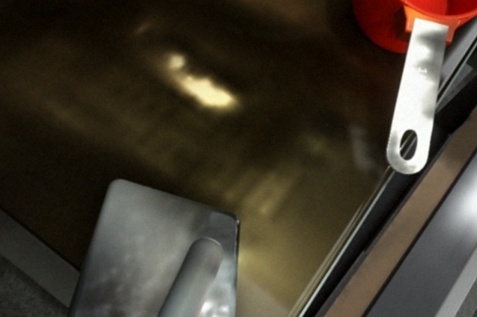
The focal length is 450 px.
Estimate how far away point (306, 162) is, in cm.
18.1
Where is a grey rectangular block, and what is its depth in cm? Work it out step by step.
Location: (164, 262)
Opposite edges: (81, 268), (235, 315)
Size in the image = sqrt((235 - 81)^2 + (315 - 268)^2) = 161 px
Actual size: about 4.9 cm
Distance from the camera = focal length * actual size / size in the image = 450 * 4.9 / 161 = 13.7 cm
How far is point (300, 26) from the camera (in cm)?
20.9
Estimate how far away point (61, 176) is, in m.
0.160
